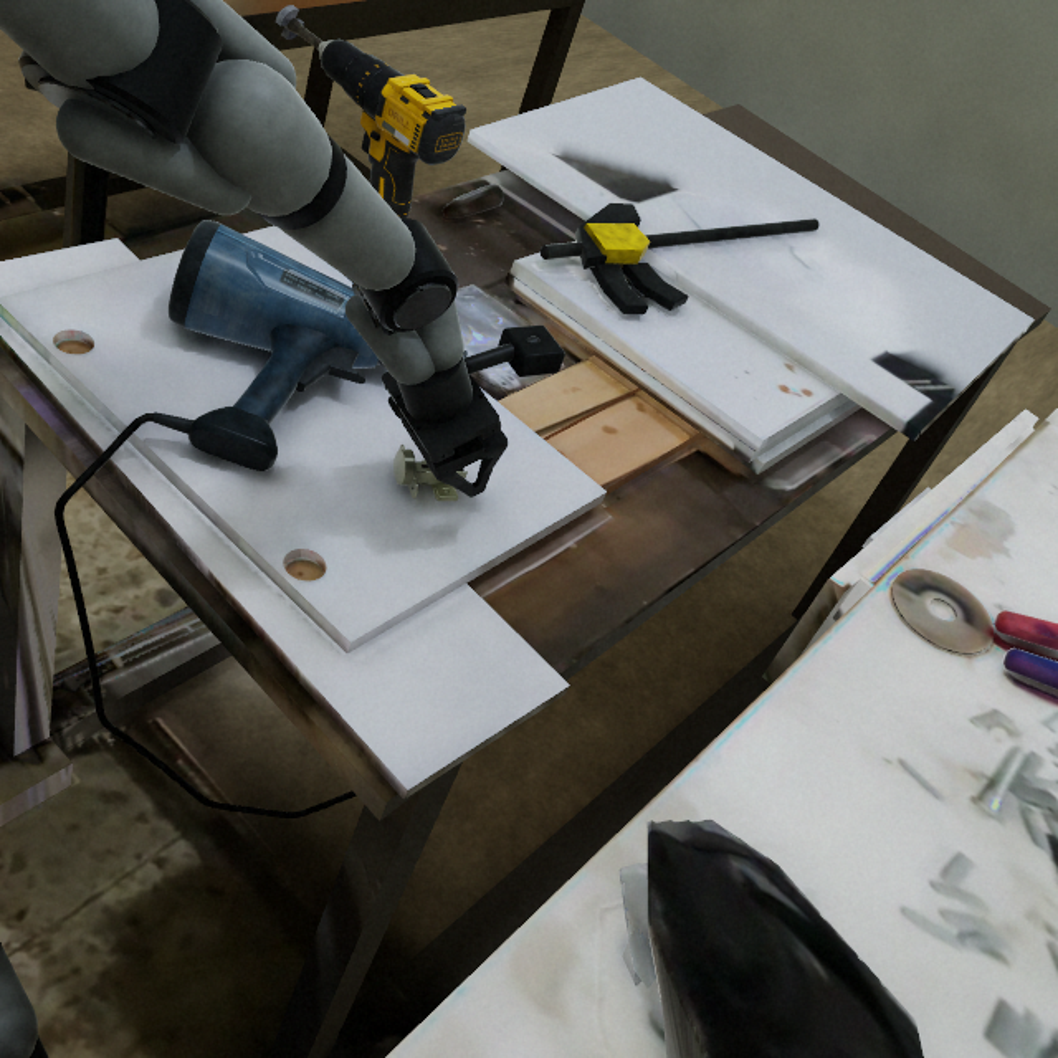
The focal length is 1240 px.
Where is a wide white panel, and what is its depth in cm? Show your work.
Position in the image: (820, 311)
Edge pixels: (557, 102), (975, 381)
Apparent span = sqrt((975 - 557)^2 + (381 - 102)^2) = 503 px
Physical span ≈ 65.6 cm
Depth = focal length * physical span / apparent span = 1240 * 65.6 / 503 = 161.7 cm
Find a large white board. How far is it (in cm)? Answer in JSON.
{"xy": [432, 657], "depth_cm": 100.5}
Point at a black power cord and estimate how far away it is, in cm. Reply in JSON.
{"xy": [83, 476], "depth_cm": 101.7}
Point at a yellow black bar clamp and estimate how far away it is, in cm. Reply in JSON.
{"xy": [615, 245], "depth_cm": 139.1}
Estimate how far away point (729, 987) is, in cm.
59.5
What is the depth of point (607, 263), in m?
1.398
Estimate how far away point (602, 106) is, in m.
1.701
